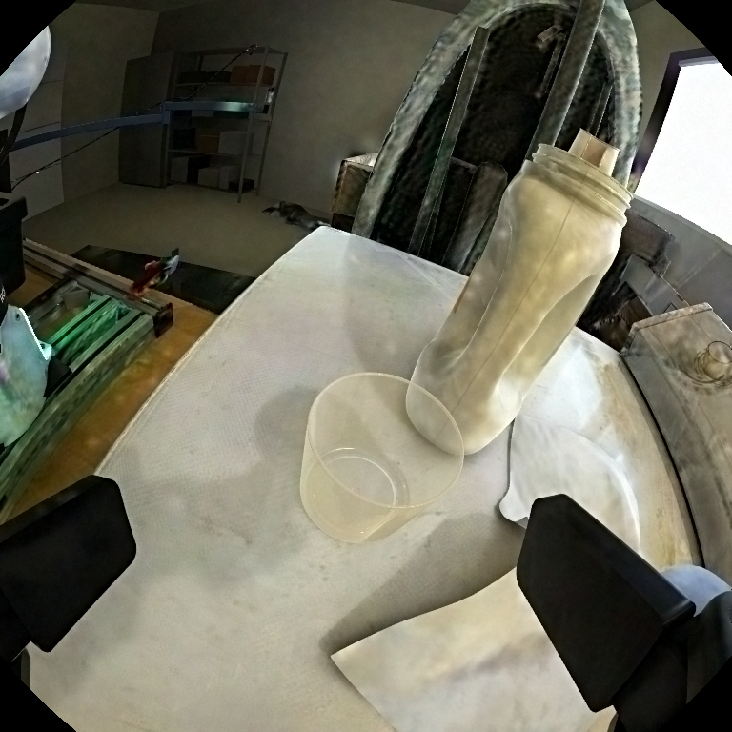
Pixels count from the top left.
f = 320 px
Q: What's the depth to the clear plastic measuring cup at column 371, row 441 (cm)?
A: 18.1 cm
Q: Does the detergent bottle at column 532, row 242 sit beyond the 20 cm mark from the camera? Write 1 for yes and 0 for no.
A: 0
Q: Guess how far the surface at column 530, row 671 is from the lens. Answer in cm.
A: 9.7 cm
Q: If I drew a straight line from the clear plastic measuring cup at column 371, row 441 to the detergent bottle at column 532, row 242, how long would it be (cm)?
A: 13.5 cm
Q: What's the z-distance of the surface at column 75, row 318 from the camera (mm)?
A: 315 mm
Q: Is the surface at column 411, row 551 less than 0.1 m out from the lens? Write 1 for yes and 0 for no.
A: 0
